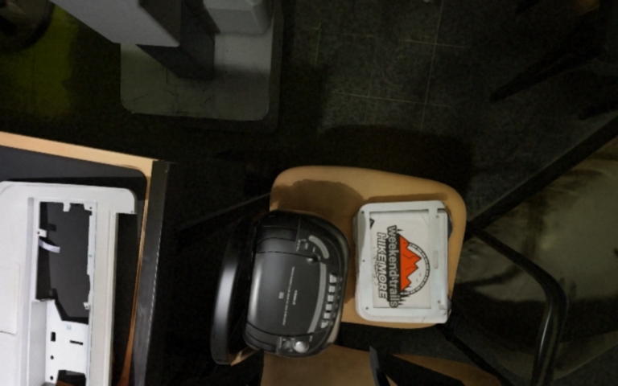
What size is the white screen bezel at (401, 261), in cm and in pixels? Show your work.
Actual span ≈ 26.0 cm
Edge pixels: (400, 201), (402, 315)
Apparent span = √((402 − 400)² + (315 − 201)²) = 114 px
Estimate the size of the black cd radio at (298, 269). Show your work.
Actual span ≈ 26.7 cm
Edge pixels: (288, 357), (305, 211)
Apparent span = √((305 − 288)² + (357 − 211)²) = 147 px
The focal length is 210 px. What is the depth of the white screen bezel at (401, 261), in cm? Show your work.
Depth = focal length × actual span / apparent span = 210 × 26.0 / 114 = 47.9 cm
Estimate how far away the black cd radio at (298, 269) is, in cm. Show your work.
Depth = focal length × actual span / apparent span = 210 × 26.7 / 147 = 38.1 cm
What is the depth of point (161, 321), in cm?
25.6
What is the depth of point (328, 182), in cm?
49.9
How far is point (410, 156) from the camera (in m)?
0.94
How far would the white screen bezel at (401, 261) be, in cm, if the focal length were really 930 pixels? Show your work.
Depth = focal length × actual span / apparent span = 930 × 26.0 / 114 = 212.1 cm
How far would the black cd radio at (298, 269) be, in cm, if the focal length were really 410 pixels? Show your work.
Depth = focal length × actual span / apparent span = 410 × 26.7 / 147 = 74.5 cm
